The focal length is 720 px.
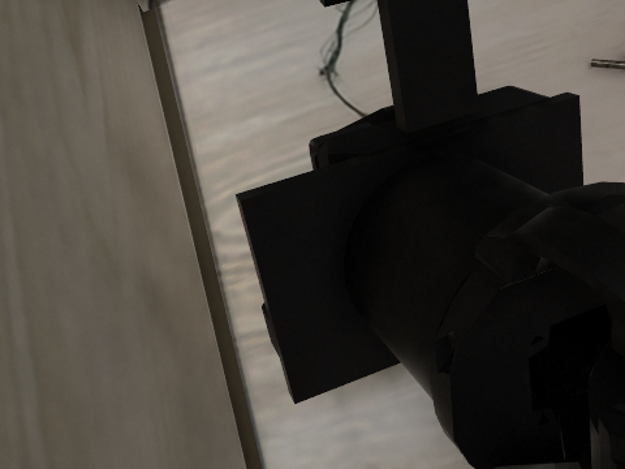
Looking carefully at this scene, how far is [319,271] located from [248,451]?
0.13 m

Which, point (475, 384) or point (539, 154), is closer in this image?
point (475, 384)

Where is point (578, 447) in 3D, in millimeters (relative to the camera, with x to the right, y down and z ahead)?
(61, 49, 163)

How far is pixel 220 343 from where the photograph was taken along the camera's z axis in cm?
32.0

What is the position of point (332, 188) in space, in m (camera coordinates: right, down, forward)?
(0.005, -0.012, 0.189)

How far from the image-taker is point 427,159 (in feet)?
0.63

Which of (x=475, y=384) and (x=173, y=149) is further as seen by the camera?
(x=173, y=149)

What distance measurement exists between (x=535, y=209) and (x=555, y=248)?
0.079 feet

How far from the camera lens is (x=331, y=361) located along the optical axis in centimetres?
20.8

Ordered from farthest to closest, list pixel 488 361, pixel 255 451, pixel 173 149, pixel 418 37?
pixel 173 149
pixel 255 451
pixel 418 37
pixel 488 361

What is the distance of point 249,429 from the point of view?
11.79 inches

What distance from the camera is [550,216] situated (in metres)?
0.12

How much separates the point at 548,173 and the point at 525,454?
9.0cm

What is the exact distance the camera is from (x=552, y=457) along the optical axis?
0.509ft

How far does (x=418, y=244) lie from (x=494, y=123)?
53 mm

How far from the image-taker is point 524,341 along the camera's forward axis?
14.1cm

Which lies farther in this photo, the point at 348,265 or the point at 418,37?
the point at 348,265

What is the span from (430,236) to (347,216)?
0.116ft

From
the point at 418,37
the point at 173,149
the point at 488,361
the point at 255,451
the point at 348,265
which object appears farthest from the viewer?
the point at 173,149

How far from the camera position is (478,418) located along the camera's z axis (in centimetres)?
14.4

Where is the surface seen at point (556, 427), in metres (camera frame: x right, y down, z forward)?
(0.052, 0.041, 0.152)

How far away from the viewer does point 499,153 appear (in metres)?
0.20

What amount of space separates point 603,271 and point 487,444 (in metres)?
0.06
